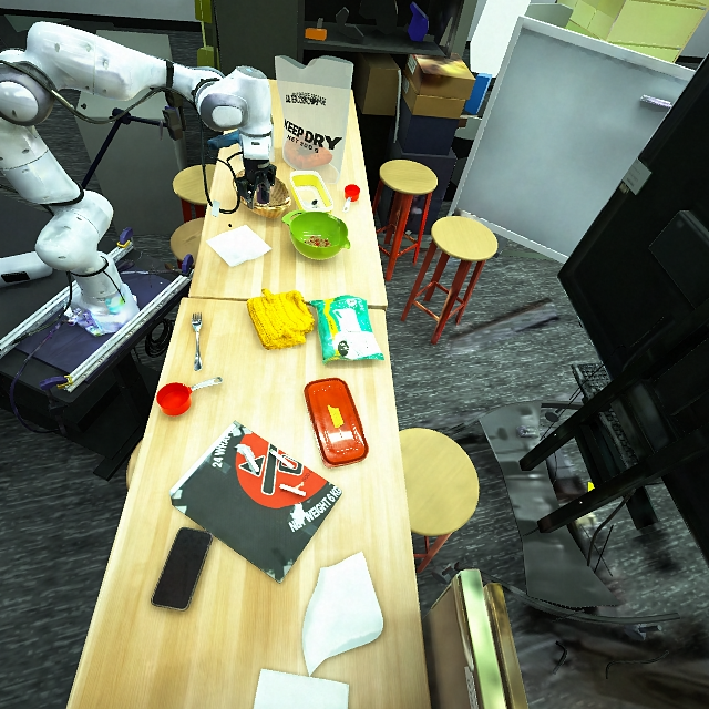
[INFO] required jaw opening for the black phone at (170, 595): 7.1cm.
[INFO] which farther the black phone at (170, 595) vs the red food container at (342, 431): The red food container.
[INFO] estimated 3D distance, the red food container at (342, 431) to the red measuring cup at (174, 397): 41.5cm.
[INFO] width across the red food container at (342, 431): 12.2cm.
